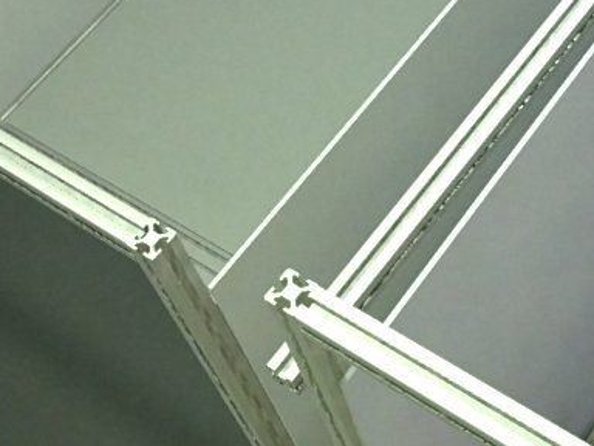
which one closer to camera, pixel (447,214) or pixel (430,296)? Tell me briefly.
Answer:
Pixel (430,296) is closest.
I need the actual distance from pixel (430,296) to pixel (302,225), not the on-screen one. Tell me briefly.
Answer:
Somewhere around 14.5 centimeters.
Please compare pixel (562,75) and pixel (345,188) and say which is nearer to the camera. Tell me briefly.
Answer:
Pixel (345,188) is closer.
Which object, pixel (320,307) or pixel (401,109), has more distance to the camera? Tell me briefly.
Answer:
Pixel (401,109) is more distant.
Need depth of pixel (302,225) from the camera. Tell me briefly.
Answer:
Looks like 112.2 centimeters.
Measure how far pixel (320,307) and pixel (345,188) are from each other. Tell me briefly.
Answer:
Estimated: 27.2 centimeters.
